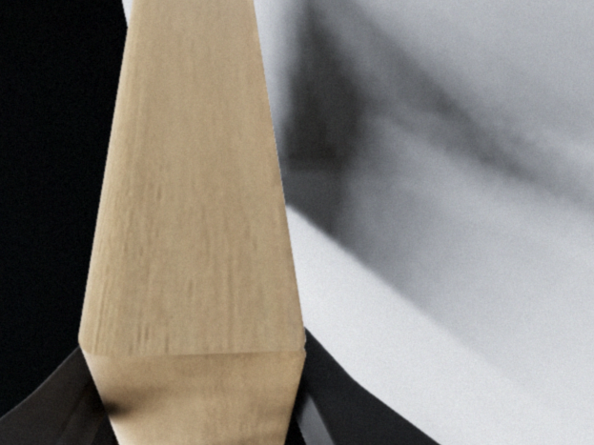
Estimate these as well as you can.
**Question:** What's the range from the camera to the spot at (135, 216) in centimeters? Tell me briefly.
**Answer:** Depth: 8 centimeters.

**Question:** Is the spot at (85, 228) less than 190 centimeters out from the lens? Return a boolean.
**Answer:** true

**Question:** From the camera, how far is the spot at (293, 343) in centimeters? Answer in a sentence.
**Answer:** It's about 7 centimeters away.

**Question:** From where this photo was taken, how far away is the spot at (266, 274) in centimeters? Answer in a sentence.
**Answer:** The depth is 7 centimeters.

